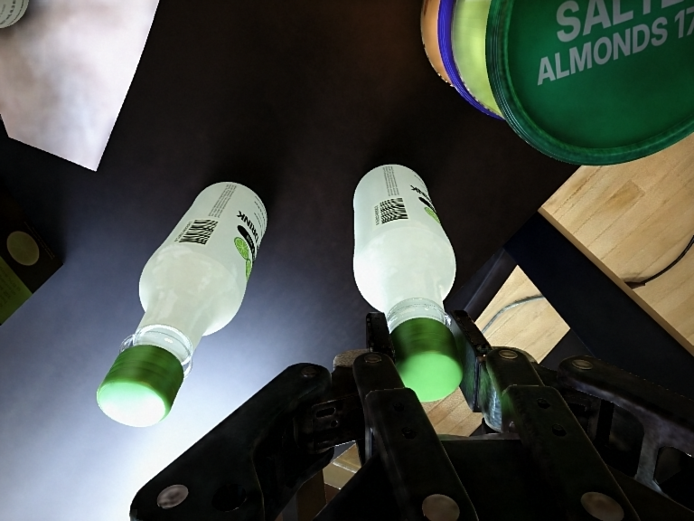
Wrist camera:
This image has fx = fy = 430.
(1) checking depth order, the green can near (468, 28) or the bottle near (407, 226) nearer the camera?
[1] the green can [2] the bottle
Solution: 1
(2) Estimate the distance between the camera and the spot at (246, 105).
[1] 516 mm [2] 131 mm [3] 1027 mm [4] 260 mm
Solution: 4
(3) Does the gap between the lens and the spot at (347, 38) exceed 120 mm?
[1] No [2] Yes
Solution: 2
(4) Measure the bottle near (407, 226) to the green can near (468, 28), straight line.
[1] 31 mm [2] 128 mm [3] 50 mm [4] 80 mm
Solution: 4
(5) Which has the larger depth value, the spot at (201, 175) or the spot at (491, 61)?
[1] the spot at (491, 61) [2] the spot at (201, 175)
Solution: 2
(6) The spot at (47, 433) — depth?
[1] 1347 mm [2] 405 mm [3] 738 mm
Solution: 2
